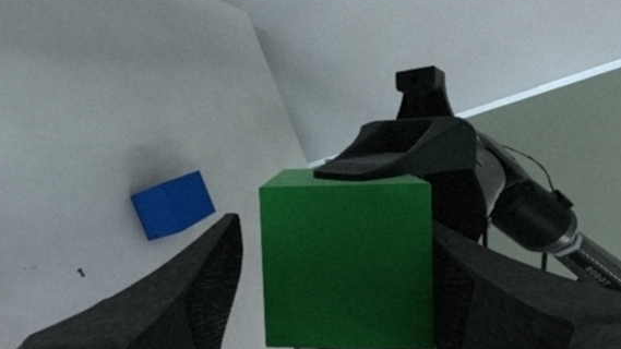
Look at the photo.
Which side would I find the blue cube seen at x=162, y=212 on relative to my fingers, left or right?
My answer: left.
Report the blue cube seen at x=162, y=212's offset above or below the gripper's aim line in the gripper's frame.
Go 6.9 cm down.
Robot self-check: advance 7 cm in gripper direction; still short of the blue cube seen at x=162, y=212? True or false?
true
